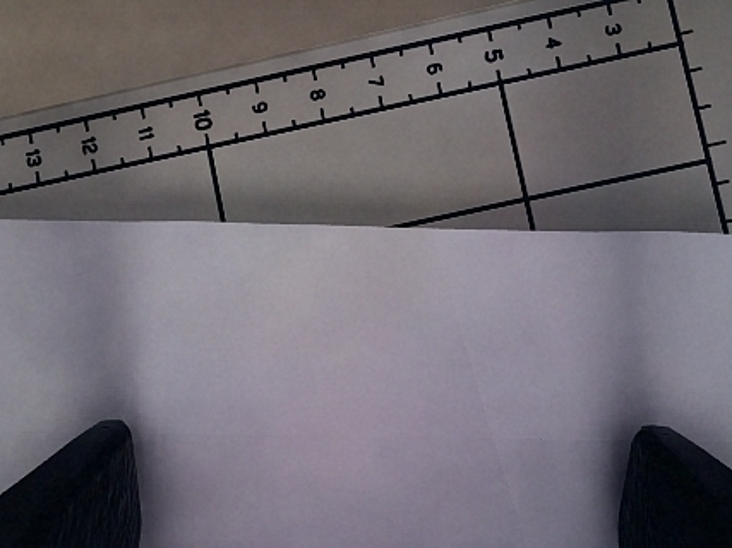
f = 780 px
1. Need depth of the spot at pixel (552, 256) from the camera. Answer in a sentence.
I'd estimate 12.6 cm.
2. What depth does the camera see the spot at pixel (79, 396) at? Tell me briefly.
Roughly 12.7 cm from the viewpoint.
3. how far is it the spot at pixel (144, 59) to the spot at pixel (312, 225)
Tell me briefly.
6.9 cm
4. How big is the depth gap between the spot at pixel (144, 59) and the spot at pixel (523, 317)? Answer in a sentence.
Depth difference is 4.3 cm.
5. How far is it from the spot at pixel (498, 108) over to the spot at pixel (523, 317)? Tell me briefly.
Around 3.5 cm, point to point.
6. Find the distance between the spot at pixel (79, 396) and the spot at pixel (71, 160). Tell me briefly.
About 4.0 cm, straight-line.
